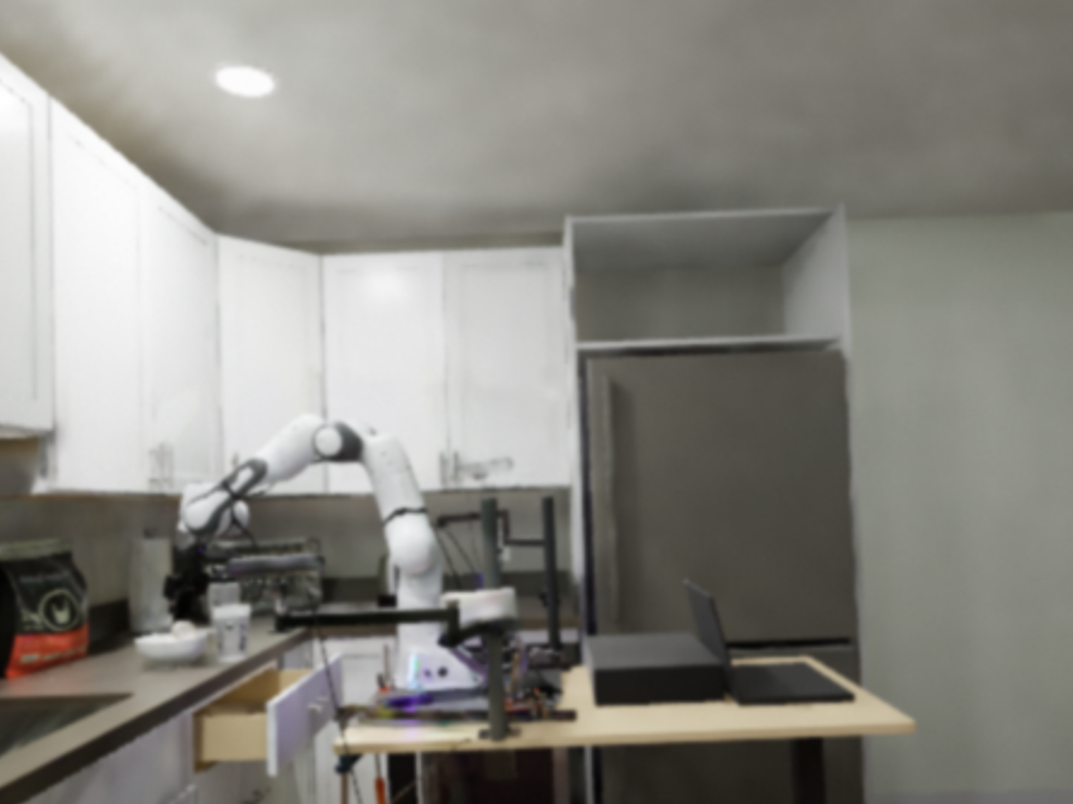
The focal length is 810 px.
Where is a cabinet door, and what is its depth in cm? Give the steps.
Position in the image: (102, 456)
Endpoints: (105, 144), (105, 490)
Apparent size = 490 - 144 = 346 px
Physical size ≈ 88.6 cm
Depth = focal length · physical size / apparent size = 810 · 88.6 / 346 = 207.4 cm
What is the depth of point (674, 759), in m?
2.575
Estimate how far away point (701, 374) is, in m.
2.614
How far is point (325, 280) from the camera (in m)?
3.019
